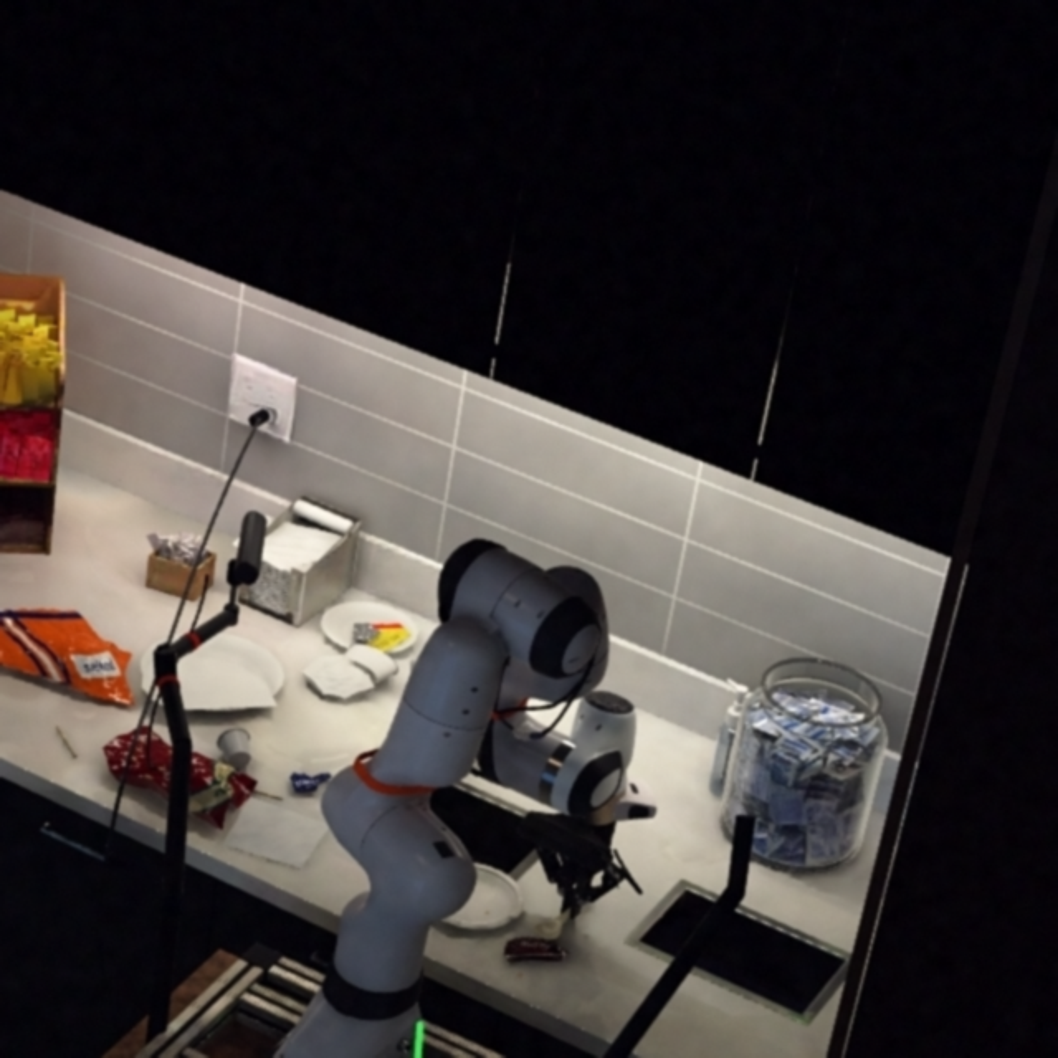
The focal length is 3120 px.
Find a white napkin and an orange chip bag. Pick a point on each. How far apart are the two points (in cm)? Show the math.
White napkin: at (296, 832), depth ≈ 440.8 cm
Orange chip bag: at (28, 637), depth ≈ 469.1 cm
Offset across the image ≈ 49.9 cm
Depth offset = 469.1 - 440.8 = 28.3 cm
Distance = √(offset across the image² + depth offset²) = √(49.9² + 28.3²) = 57.4 cm
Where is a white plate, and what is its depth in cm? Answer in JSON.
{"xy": [343, 630], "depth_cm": 488.8}
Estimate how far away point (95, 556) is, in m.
4.975
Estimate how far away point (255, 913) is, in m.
4.364
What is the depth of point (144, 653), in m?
4.726
